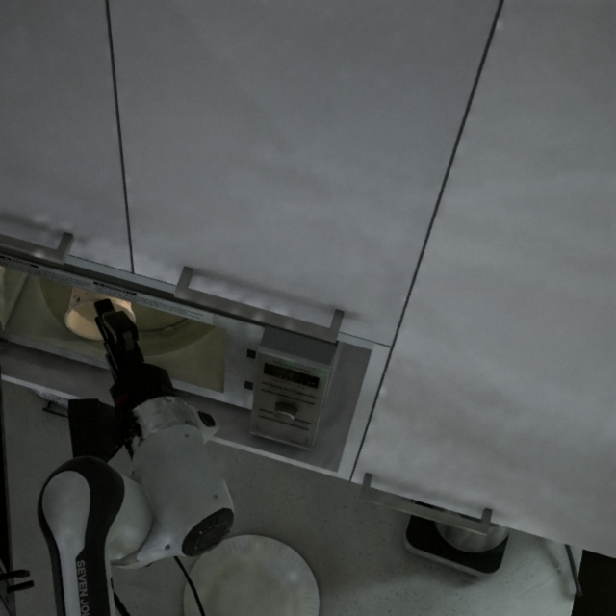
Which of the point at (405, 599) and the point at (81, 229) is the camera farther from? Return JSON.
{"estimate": "point at (405, 599)"}
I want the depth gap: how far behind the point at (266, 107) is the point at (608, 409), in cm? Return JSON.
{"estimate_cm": 29}
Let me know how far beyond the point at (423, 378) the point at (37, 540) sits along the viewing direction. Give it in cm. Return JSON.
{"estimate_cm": 76}
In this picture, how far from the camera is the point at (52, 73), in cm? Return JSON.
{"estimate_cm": 107}
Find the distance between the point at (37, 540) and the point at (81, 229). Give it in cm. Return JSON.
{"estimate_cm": 100}
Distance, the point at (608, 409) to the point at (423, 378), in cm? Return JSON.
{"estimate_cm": 20}
